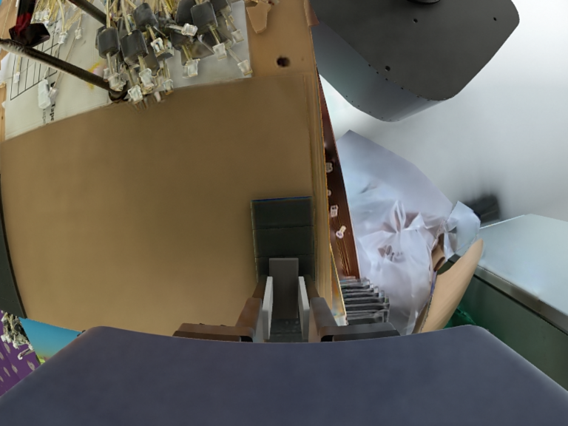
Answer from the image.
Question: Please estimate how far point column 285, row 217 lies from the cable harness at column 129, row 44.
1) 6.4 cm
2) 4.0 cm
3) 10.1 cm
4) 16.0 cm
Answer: 4)

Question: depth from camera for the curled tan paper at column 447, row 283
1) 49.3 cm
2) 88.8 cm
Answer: 1)

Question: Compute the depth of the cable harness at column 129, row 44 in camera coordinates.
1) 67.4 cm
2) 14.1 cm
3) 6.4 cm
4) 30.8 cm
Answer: 2)

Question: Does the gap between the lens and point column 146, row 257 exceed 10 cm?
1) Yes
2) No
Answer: 1)

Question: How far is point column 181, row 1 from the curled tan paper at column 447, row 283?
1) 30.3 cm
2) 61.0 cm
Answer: 2)

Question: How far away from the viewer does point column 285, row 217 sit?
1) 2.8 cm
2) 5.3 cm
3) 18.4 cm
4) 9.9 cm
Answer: 3)

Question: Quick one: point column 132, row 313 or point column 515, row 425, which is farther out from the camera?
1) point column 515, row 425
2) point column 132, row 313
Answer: 2)

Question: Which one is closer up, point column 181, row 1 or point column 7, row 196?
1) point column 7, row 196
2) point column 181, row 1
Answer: 2)

